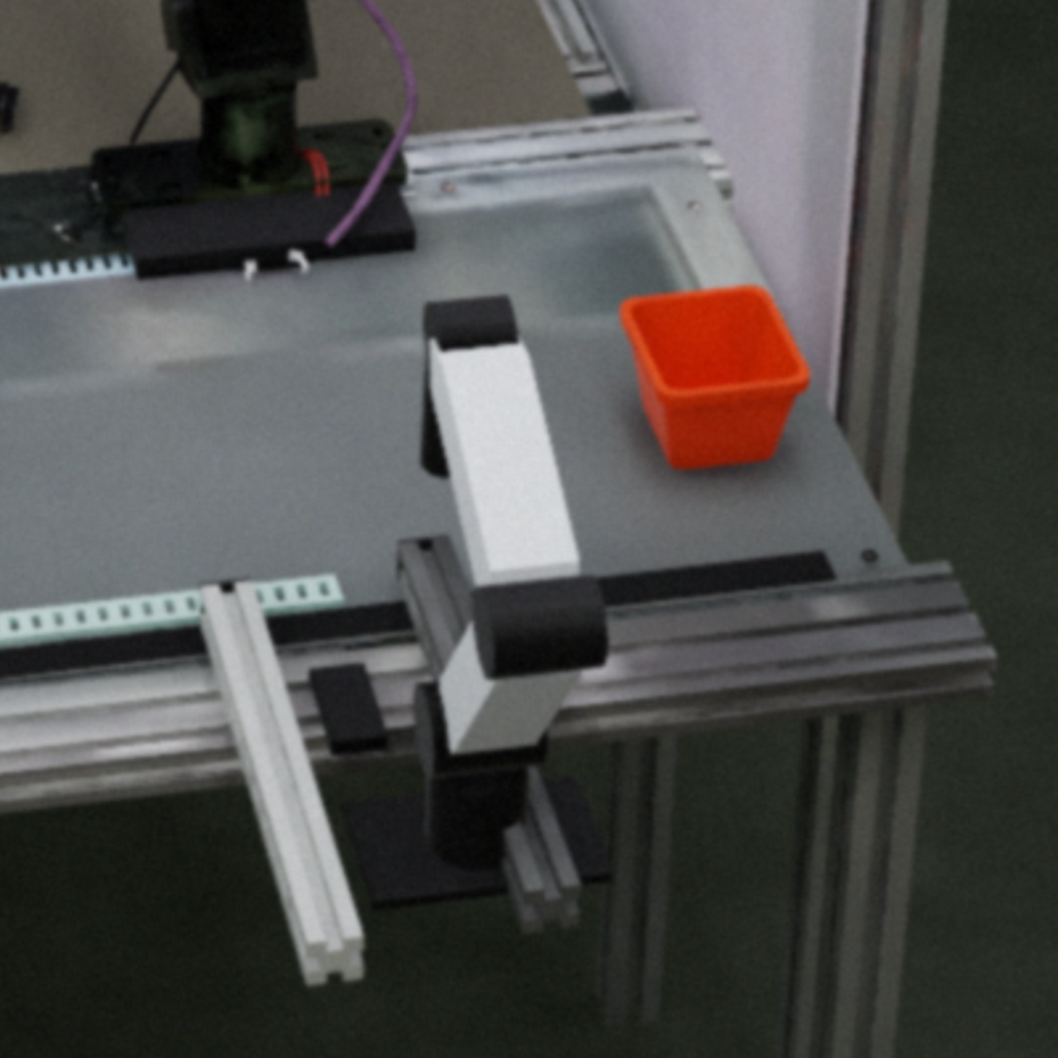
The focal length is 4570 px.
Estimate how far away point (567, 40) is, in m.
3.17
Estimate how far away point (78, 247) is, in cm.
292.2
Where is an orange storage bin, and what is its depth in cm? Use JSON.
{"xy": [744, 358], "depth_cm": 276.5}
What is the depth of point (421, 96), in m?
3.08
